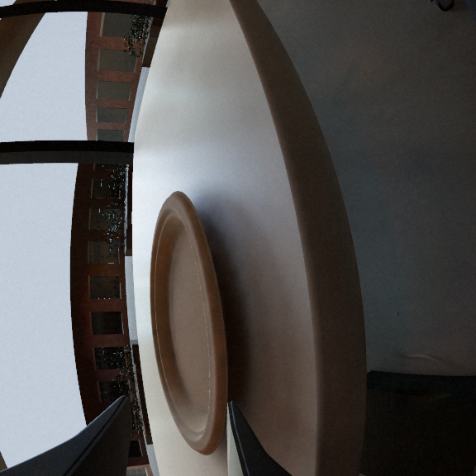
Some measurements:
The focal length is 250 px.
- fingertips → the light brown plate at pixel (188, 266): 15.0 centimetres
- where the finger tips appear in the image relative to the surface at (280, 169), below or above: below
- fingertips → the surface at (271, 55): 18.0 centimetres
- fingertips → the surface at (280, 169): 10.1 centimetres
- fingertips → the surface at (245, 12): 23.4 centimetres
